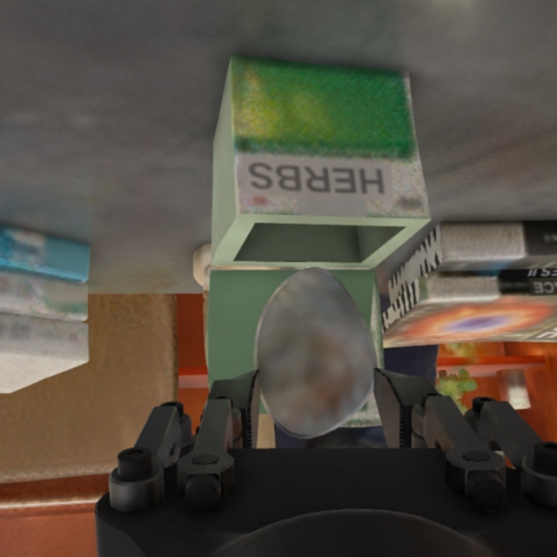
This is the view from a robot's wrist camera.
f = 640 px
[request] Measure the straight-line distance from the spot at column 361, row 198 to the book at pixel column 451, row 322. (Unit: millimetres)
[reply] Around 322 millimetres.
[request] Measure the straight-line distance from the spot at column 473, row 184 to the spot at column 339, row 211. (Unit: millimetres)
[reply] Around 180 millimetres.
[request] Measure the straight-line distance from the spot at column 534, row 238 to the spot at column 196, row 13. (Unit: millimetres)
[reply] Around 314 millimetres.
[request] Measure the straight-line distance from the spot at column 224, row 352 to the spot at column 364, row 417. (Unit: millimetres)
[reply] Around 190 millimetres.
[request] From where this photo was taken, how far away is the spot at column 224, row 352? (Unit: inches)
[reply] Around 12.5 inches.
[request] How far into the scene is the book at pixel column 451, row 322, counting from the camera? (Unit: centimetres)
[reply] Around 55.3 centimetres.
